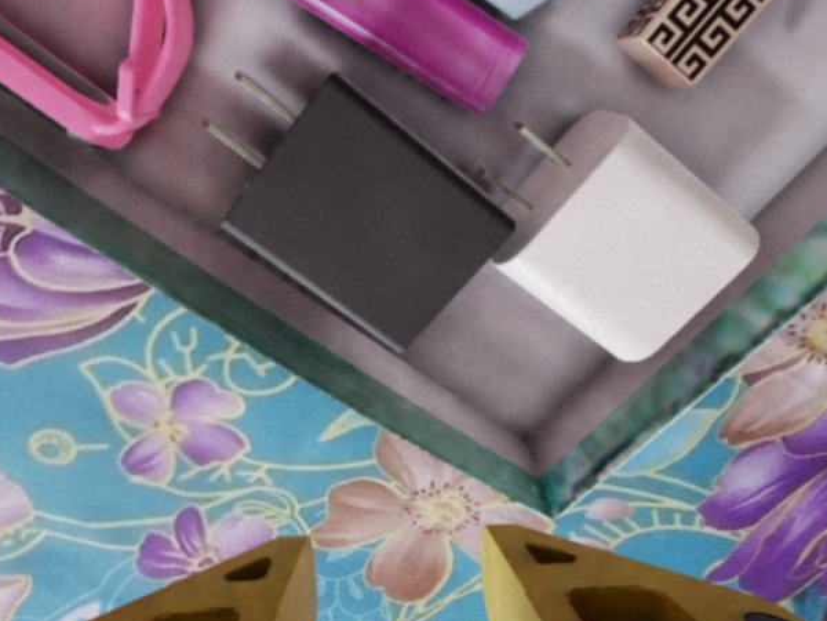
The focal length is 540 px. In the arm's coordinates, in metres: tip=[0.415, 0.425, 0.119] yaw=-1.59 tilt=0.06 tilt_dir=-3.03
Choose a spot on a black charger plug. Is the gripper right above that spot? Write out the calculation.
Black charger plug: at (302, 210)
Where the gripper would land: (379, 336)
Gap right in the image: about -0.014 m
Gap up in the image: about 0.047 m
Image right, in the arm's axes = (cos(yaw), sin(yaw)) = (cos(-1.59), sin(-1.59)) = (-0.019, -1.000)
Image up, in the arm's axes = (-sin(yaw), cos(yaw)) = (1.000, -0.019)
Move = gap right * image right + gap up * image up = -0.014 * (-0.019, -1.000) + 0.047 * (1.000, -0.019) = (0.047, 0.013) m
New position = tip + move = (0.415, 0.425) + (0.047, 0.013) = (0.462, 0.438) m
Distance to move = sqrt(0.047^2 + 0.013^2) = 0.049 m
Lined up (within 0.02 m)? 0.049 >= 0.02, so no
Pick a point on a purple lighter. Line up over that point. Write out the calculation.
Purple lighter: at (393, 2)
Where the gripper would land: (379, 336)
Gap right in the image: about 0.008 m
Gap up in the image: about 0.087 m
Image right, in the arm's axes = (cos(yaw), sin(yaw)) = (cos(-1.59), sin(-1.59)) = (-0.019, -1.000)
Image up, in the arm's axes = (-sin(yaw), cos(yaw)) = (1.000, -0.019)
Move = gap right * image right + gap up * image up = 0.008 * (-0.019, -1.000) + 0.087 * (1.000, -0.019) = (0.087, -0.010) m
New position = tip + move = (0.415, 0.425) + (0.087, -0.010) = (0.502, 0.415) m
Distance to move = sqrt(0.087^2 + (-0.010)^2) = 0.088 m
Lined up already (within 0.02 m)? 0.088 >= 0.02, so no
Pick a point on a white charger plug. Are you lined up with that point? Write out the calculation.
White charger plug: at (591, 210)
Where the gripper would land: (379, 336)
Gap right in the image: about 0.047 m
Gap up in the image: about 0.042 m
Image right, in the arm's axes = (cos(yaw), sin(yaw)) = (cos(-1.59), sin(-1.59)) = (-0.019, -1.000)
Image up, in the arm's axes = (-sin(yaw), cos(yaw)) = (1.000, -0.019)
Move = gap right * image right + gap up * image up = 0.047 * (-0.019, -1.000) + 0.042 * (1.000, -0.019) = (0.041, -0.048) m
New position = tip + move = (0.415, 0.425) + (0.041, -0.048) = (0.456, 0.377) m
Distance to move = sqrt(0.041^2 + (-0.048)^2) = 0.063 m
Lined up (within 0.02 m)? 0.063 >= 0.02, so no
